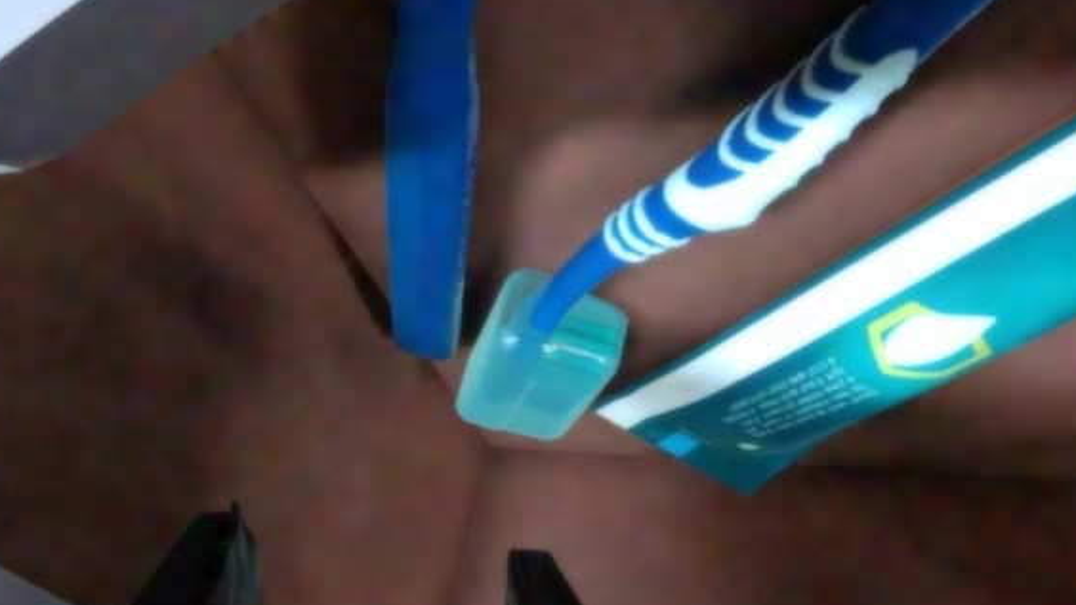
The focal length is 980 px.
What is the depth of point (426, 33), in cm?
10.8
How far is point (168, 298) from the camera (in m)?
0.139
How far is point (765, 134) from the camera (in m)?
0.117
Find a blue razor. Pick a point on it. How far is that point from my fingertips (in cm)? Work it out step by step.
Where the fingertips would meet: at (384, 574), depth: about 10.1 cm
Blue razor: at (426, 289), depth: about 15.5 cm
Forward = object depth - fingertip depth = 15.5 - 10.1 = 5.4 cm
Right of the fingertips: about 0.4 cm
Down from the fingertips: about -3.3 cm
Total distance = sqrt(forward^2 + right^2 + down^2) = sqrt(5.4^2 + 0.4^2 + (-3.3)^2) = 6.3 cm
